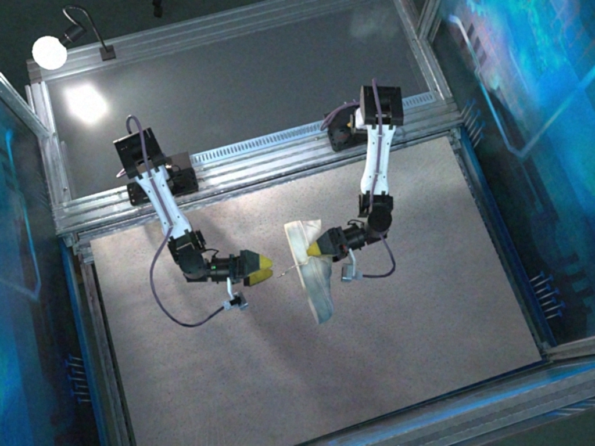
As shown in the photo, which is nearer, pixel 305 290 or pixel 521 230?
pixel 305 290

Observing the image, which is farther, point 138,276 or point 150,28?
point 150,28

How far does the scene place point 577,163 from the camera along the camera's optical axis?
1.297m

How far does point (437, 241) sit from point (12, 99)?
4.023 ft

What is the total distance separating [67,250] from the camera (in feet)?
5.806

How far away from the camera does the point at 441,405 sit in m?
1.419

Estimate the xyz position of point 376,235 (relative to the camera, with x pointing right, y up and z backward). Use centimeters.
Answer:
(18.5, -2.9, -140.3)

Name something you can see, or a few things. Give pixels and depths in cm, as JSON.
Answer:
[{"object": "white shoe", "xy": [309, 276], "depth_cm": 139.7}]

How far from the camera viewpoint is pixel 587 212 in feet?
4.310

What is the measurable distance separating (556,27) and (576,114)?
18.3 cm

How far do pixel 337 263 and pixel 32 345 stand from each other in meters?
0.812

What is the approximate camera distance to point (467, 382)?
5.270ft

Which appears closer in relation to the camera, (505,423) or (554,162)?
(505,423)

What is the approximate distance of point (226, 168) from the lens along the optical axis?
5.826ft

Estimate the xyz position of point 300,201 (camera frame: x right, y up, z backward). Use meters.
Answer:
(0.008, 0.062, -1.750)

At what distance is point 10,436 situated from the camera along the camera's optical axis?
108.2 centimetres

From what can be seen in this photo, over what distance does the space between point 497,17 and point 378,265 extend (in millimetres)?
715

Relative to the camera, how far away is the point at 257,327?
164.0 centimetres
